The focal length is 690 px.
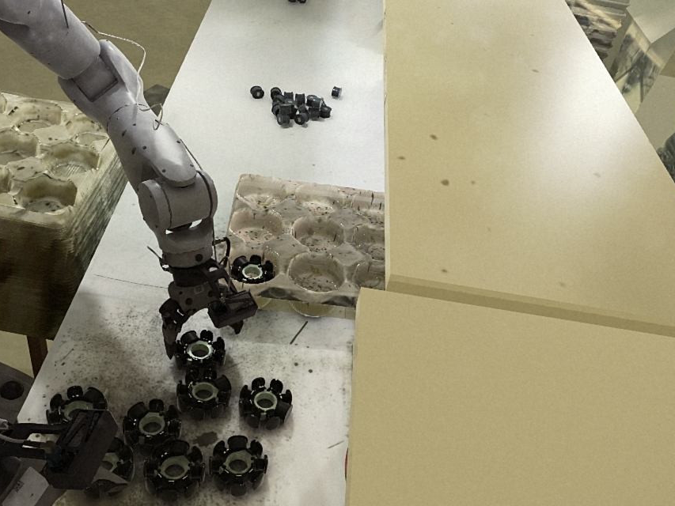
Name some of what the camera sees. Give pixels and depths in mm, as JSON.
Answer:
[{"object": "clear plastic tray", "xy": [350, 311], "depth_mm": 1245}, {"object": "black hub", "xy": [192, 342], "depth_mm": 1149}]

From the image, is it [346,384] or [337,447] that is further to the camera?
[346,384]

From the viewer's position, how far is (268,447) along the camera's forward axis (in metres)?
1.042

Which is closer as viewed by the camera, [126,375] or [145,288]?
[126,375]

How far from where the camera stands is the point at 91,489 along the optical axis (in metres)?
0.920

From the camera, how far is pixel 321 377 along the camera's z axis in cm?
116.3

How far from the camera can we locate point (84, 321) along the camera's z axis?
1175mm

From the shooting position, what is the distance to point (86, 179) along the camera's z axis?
4.440ft

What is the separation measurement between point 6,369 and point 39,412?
60.0cm

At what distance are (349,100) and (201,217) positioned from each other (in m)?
1.025

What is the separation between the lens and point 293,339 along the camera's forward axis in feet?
3.999

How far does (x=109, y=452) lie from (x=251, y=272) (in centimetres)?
42.3

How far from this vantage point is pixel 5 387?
1446mm

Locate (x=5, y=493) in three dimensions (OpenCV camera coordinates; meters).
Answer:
(-0.293, 0.213, 0.613)

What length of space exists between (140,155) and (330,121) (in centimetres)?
89.5

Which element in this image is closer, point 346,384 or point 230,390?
point 230,390

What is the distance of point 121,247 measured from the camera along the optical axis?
1.332 metres

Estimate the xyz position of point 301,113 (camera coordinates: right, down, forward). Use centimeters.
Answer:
(-9.3, -36.5, 179.5)
